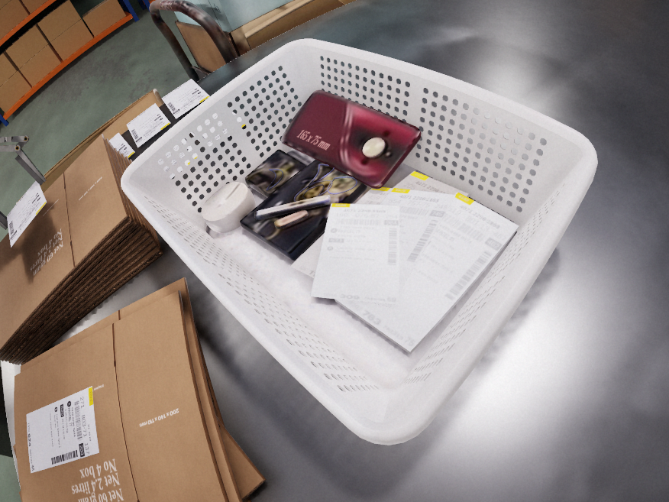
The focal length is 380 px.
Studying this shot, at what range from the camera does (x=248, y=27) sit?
2.494 ft

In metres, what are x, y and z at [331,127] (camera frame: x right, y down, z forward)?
(-0.004, -0.152, 0.456)

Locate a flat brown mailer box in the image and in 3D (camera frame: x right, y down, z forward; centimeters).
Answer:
[18,279], at (-46.8, 3.3, 42.7)

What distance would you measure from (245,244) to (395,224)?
173 millimetres

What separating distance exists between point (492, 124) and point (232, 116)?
0.973 feet

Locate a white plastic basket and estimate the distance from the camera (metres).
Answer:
[489,307], 0.218 metres

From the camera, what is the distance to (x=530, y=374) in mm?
293

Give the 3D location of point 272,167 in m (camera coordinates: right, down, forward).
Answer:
(-0.079, -0.106, 0.473)

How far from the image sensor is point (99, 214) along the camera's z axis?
0.425m

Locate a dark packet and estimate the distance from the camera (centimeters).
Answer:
(274, 183), 45.6 centimeters

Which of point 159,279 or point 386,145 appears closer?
point 386,145

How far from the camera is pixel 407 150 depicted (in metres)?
0.403

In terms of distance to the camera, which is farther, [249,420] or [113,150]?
[113,150]

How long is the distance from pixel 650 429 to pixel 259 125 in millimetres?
546

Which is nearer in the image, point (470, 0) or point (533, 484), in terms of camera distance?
point (533, 484)

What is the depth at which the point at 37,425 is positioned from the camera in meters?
0.325

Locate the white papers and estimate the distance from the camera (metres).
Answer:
[412, 255], 0.367 metres

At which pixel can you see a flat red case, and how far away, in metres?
(338, 145), 0.446 metres

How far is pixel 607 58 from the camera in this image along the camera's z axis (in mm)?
509

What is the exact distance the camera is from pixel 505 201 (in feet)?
1.206

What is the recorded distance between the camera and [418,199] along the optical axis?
1.322ft

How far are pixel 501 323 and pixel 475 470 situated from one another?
0.476 ft
